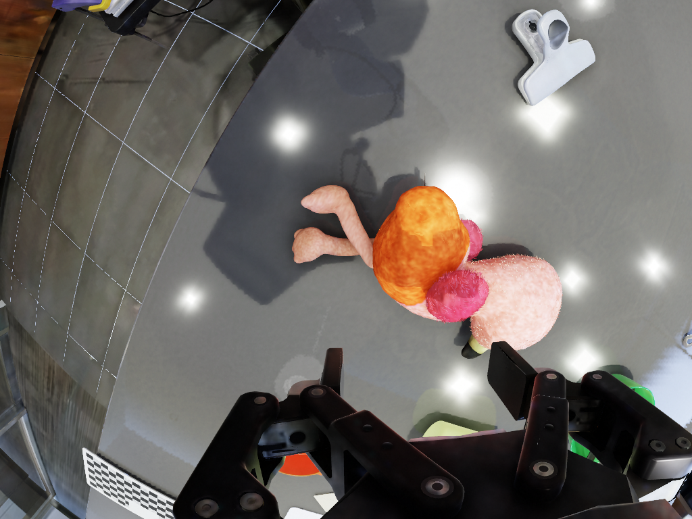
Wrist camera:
What distance separates the checkerboard sheet located at x=108, y=479 from the camera?
Options: 901mm | 480mm | 1692mm
480mm

Is the white clip located at x=547, y=57 at less than 400mm from the camera?
Options: No | Yes
Yes

Given the spot at x=524, y=308 and the spot at x=155, y=207, return the one farther from the camera.
Options: the spot at x=524, y=308 | the spot at x=155, y=207
the spot at x=155, y=207

How far off is the checkerboard sheet located at x=108, y=479 from the white clip located at x=547, y=57?
Options: 446mm | 890mm | 224mm | 1773mm
890mm

How far away does the spot at x=536, y=417 sit from the point where this was shot?
Options: 155mm | 43mm | 22mm | 81mm
81mm

Estimate the camera's range to the spot at x=539, y=385.
Options: 553mm | 105mm | 182mm | 317mm
105mm

Where along the depth axis is the spot at x=233, y=460, counting from the camera?
Options: 41mm | 137mm | 75mm | 23mm
75mm

